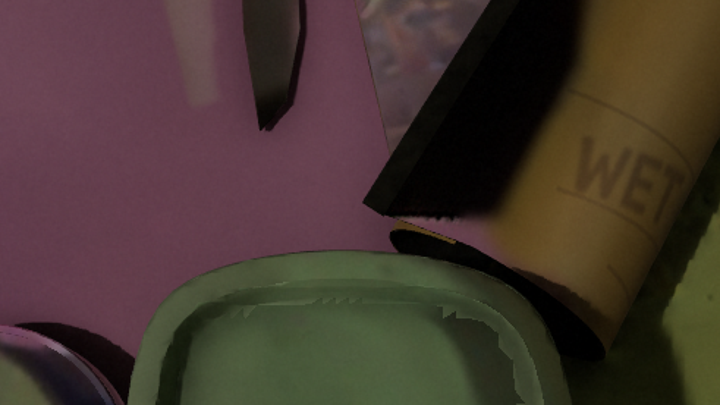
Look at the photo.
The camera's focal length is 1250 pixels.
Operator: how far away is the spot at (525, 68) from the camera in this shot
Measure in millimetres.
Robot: 281
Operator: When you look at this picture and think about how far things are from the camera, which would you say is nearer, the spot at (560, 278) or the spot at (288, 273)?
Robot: spot at (288, 273)
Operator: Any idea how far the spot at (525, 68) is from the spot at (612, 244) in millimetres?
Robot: 44
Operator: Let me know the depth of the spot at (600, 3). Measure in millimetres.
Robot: 278
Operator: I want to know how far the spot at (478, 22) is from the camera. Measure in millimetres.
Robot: 292
